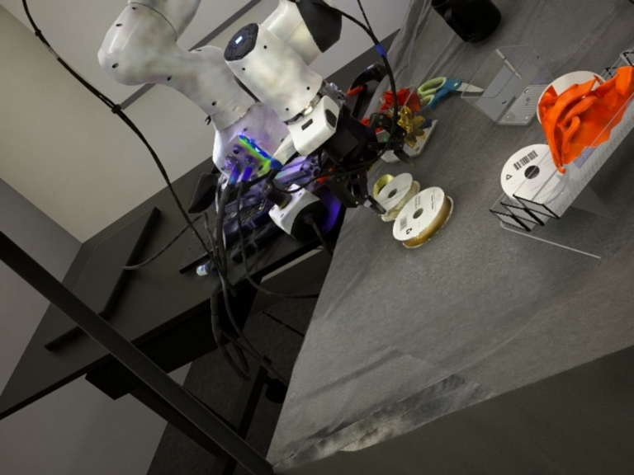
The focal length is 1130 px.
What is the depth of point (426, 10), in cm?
227.1
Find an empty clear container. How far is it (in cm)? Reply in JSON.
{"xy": [518, 74], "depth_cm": 162.2}
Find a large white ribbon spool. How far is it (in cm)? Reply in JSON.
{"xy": [422, 208], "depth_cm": 168.6}
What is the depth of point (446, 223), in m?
1.646
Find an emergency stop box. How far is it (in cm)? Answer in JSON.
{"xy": [286, 212], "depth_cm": 196.6}
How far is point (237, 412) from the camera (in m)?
3.099
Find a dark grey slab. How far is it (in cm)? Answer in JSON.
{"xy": [104, 296], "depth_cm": 253.6}
